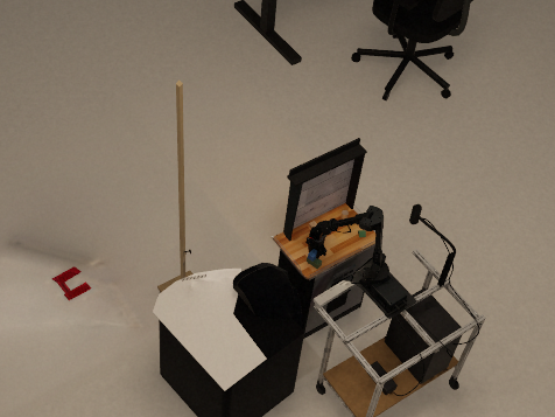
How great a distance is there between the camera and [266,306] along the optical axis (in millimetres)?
3360

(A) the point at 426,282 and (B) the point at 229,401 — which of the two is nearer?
(B) the point at 229,401

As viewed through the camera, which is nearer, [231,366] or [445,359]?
[231,366]

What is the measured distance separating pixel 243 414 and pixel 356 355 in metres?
0.56

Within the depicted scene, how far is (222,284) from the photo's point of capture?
3484 millimetres

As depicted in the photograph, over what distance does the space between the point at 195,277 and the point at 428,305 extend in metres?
0.97

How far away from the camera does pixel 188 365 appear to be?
11.109 feet

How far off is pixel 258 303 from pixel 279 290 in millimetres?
101

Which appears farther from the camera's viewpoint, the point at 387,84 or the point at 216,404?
the point at 387,84

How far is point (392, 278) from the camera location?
3474mm

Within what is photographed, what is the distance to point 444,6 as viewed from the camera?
4.48m

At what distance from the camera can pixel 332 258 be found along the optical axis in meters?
3.55

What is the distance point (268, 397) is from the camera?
11.680 feet

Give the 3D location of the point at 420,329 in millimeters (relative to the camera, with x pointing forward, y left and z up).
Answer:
(3369, -565, -480)

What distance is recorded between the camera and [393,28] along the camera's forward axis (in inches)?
186.94

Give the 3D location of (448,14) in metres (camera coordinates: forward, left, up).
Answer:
(4.607, -0.921, 1.044)

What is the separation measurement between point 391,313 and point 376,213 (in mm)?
451
